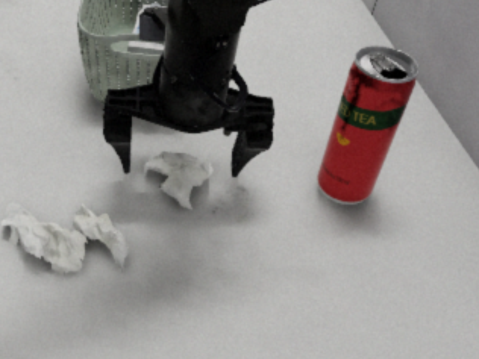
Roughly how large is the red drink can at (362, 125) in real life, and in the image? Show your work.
Real size ≈ 15.2 cm
Opposite edges: (333, 201), (393, 48)
Size in pixels = √((393 - 333)² + (201 - 48)²) = 164 px
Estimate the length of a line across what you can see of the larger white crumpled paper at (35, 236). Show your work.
Real size ≈ 8.2 cm
Opposite edges: (1, 221), (83, 258)
Size in pixels = √((83 - 1)² + (258 - 221)²) = 90 px
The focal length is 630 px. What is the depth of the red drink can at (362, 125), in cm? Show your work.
Depth = focal length × real size / size in pixels = 630 × 15.2 / 164 = 58.4 cm
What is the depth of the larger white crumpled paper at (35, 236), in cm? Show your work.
Depth = focal length × real size / size in pixels = 630 × 8.2 / 90 = 57.4 cm
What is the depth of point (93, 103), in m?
0.706
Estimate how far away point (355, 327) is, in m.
0.516
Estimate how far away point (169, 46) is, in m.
0.477
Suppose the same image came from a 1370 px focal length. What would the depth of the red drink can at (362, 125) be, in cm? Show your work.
Depth = focal length × real size / size in pixels = 1370 × 15.2 / 164 = 127.0 cm
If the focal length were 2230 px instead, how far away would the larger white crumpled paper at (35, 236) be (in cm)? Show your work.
Depth = focal length × real size / size in pixels = 2230 × 8.2 / 90 = 203.2 cm
